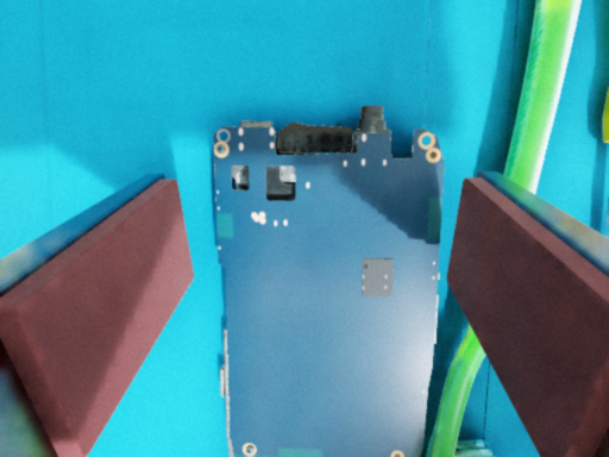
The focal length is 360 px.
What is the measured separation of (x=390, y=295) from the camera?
9.0 cm

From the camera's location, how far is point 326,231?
8.9 cm

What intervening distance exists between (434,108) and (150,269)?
75 mm

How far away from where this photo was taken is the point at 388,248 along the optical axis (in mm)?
89

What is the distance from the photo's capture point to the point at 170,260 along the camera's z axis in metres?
0.069

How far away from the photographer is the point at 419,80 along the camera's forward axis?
90 millimetres

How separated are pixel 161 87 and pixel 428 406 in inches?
4.37

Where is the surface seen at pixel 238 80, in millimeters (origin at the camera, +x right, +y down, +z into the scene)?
(-17, -38, 93)

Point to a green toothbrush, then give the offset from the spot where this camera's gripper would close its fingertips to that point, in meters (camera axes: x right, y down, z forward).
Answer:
(532,113), offset (0.048, -0.026, 0.005)

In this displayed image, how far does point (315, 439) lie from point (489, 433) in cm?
4.7

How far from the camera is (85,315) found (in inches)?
1.75

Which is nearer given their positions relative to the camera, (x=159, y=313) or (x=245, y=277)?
(x=159, y=313)

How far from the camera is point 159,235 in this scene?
0.065 meters

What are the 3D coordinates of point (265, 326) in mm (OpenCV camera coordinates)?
(-10, 25, 94)

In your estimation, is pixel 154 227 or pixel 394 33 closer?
pixel 154 227

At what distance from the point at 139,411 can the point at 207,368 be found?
24 millimetres

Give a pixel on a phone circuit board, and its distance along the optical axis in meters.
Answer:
(309, 281), 0.091 meters

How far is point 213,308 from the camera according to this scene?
100 mm
